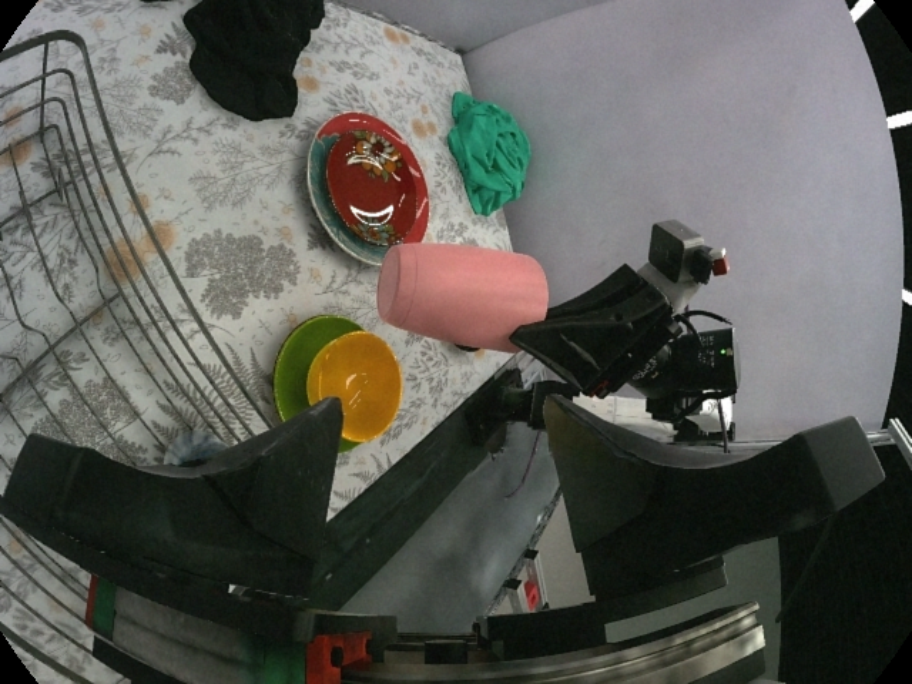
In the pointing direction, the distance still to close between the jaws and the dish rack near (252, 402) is 4.2 centimeters.
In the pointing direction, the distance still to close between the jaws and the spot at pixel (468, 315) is 9.0 centimeters.
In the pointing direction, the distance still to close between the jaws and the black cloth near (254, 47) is 34.5 centimeters.
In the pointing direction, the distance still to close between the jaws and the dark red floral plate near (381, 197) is 37.4 centimeters.
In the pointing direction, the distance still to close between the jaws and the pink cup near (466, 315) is 9.0 centimeters.
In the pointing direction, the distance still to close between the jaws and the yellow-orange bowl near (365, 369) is 17.5 centimeters.
